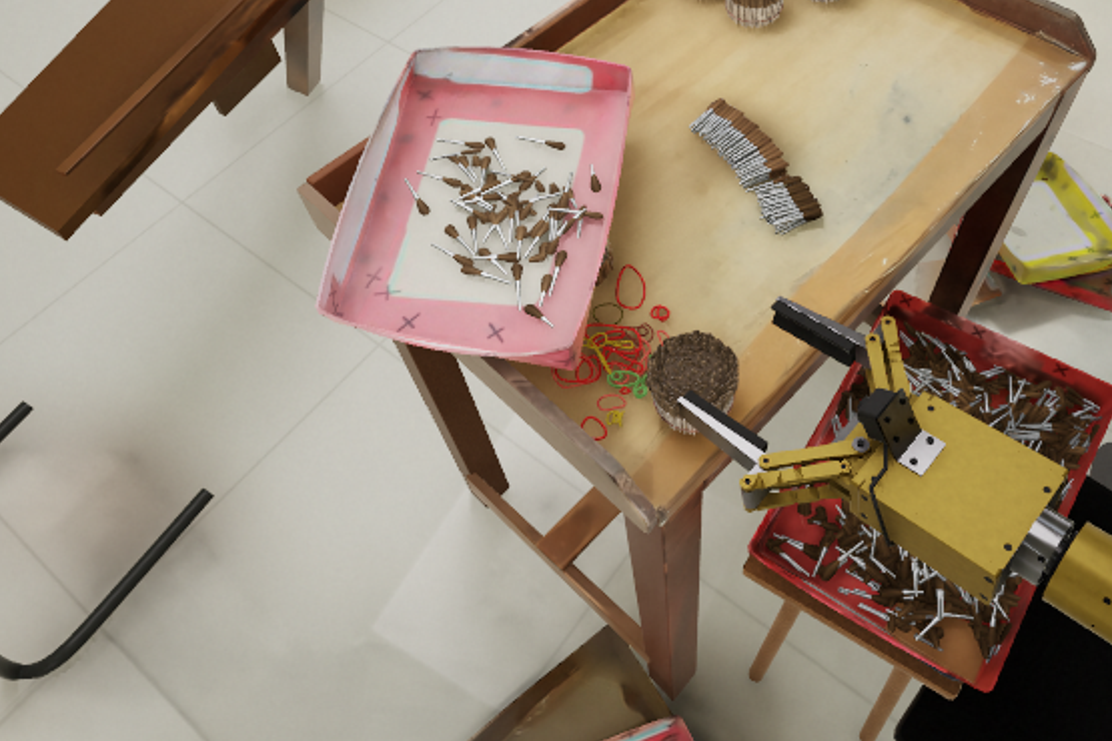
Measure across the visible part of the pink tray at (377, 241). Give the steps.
Physical size ≈ 22.7 cm
Edges: (356, 167), (610, 225)
Apparent size = √((610 − 356)² + (225 − 167)²) = 261 px
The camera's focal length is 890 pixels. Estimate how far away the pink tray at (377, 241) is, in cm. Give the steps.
Distance from the camera = focal length × physical size / apparent size = 890 × 22.7 / 261 = 77.4 cm
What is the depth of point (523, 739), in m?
1.250
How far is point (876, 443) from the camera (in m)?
0.551
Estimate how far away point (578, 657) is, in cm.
126.2
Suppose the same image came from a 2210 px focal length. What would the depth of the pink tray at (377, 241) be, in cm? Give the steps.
Distance from the camera = focal length × physical size / apparent size = 2210 × 22.7 / 261 = 192.2 cm
